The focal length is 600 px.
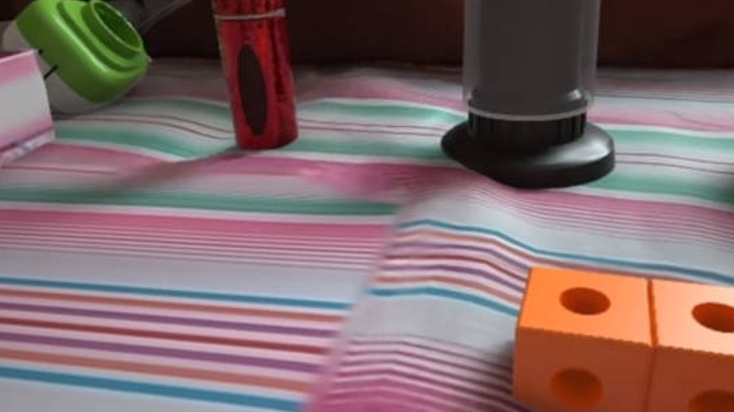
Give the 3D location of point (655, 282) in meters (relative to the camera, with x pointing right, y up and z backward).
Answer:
(0.050, -0.013, -0.100)

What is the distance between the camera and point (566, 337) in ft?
0.295

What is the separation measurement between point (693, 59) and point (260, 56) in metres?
0.218

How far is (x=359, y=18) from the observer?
32.3cm

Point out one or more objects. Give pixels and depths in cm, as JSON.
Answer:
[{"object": "black gray container", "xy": [538, 143], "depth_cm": 19.0}, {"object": "red perfume atomizer tube", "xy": [254, 26], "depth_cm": 20.8}]

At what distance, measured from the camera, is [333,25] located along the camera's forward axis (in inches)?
12.99

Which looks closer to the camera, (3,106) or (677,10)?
(3,106)

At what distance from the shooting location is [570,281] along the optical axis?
0.103 meters

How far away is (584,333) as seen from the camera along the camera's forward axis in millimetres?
90

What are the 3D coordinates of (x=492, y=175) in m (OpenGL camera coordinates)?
(0.040, 0.009, -0.188)

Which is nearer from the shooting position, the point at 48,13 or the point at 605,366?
the point at 605,366

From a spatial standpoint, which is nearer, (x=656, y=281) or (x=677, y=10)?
(x=656, y=281)

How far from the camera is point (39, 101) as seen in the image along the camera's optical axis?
0.838 feet

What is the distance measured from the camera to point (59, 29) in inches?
11.28

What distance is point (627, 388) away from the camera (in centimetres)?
9.0

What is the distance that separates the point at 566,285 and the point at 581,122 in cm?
10.8

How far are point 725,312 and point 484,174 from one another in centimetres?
10.2
